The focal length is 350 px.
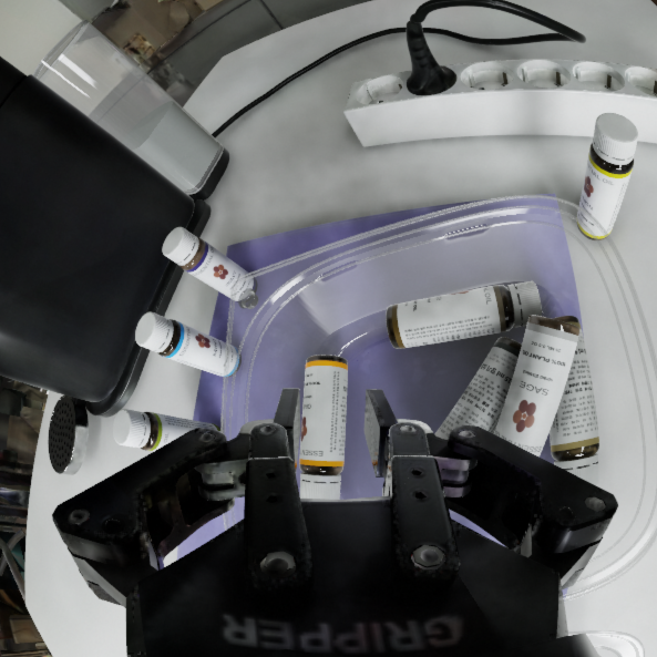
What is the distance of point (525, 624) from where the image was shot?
0.116 feet

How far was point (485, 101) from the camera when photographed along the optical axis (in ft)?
0.60

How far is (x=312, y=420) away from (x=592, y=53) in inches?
15.81

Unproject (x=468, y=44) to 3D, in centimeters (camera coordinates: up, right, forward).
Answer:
(29.3, 14.8, 25.4)

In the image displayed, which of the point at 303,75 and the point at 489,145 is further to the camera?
the point at 303,75

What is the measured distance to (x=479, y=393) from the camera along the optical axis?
0.463 feet

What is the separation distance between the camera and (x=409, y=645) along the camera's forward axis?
36 mm

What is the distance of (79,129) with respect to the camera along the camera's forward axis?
0.20 meters

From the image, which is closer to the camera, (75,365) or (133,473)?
(133,473)

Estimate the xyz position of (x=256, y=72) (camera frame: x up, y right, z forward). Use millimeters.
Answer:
(401, -111, 432)

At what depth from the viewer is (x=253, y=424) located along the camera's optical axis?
0.389 feet

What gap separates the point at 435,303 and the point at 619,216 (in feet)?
0.45

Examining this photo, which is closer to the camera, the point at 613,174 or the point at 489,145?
the point at 613,174

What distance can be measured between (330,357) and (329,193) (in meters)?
0.14

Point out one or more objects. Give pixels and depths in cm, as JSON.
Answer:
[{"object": "black power cord", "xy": [429, 6], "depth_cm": 13.2}, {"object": "white power strip", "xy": [498, 101], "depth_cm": 17.8}, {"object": "white cylindrical container", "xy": [318, 410], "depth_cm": 17.3}, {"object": "perforated disc", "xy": [62, 453], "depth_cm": 27.5}]

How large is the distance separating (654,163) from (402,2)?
433 millimetres

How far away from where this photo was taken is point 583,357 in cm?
12.5

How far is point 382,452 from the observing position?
0.11 m
